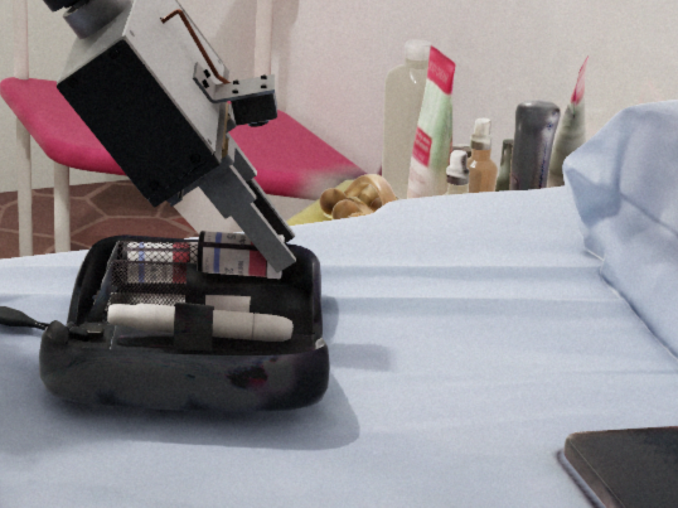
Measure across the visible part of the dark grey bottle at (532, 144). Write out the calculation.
Real size: about 3.9 cm
Opposite edges: (513, 143), (553, 147)
Apparent size = sqrt((553 - 513)^2 + (147 - 143)^2) = 40 px
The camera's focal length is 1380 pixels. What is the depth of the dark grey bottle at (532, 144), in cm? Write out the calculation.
Depth = focal length * real size / apparent size = 1380 * 3.9 / 40 = 134.6 cm
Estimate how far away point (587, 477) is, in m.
0.675
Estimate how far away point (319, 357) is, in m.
0.707
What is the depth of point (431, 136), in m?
1.405
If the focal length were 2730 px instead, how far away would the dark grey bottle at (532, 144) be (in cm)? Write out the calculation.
Depth = focal length * real size / apparent size = 2730 * 3.9 / 40 = 266.2 cm
